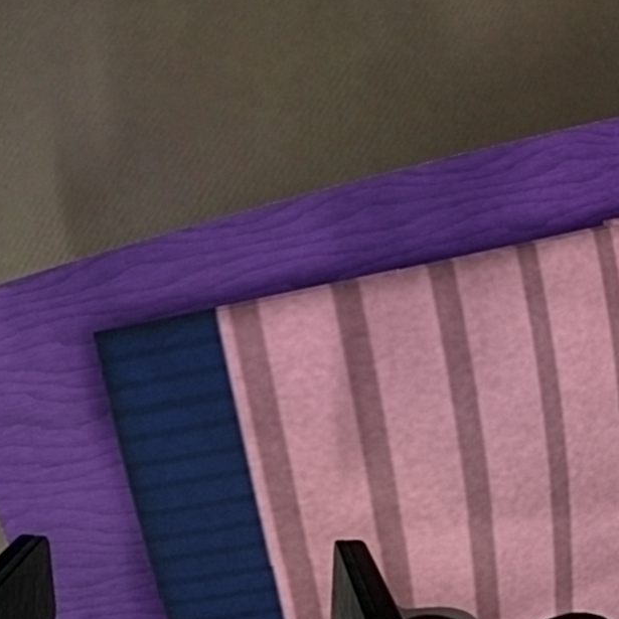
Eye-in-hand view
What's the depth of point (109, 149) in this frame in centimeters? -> About 24.4 cm.
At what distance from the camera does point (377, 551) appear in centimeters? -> About 15.3 cm.
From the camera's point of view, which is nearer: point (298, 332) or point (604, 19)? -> Point (298, 332).
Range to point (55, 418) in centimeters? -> About 15.2 cm.
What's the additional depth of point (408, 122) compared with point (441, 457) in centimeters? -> About 10.3 cm.
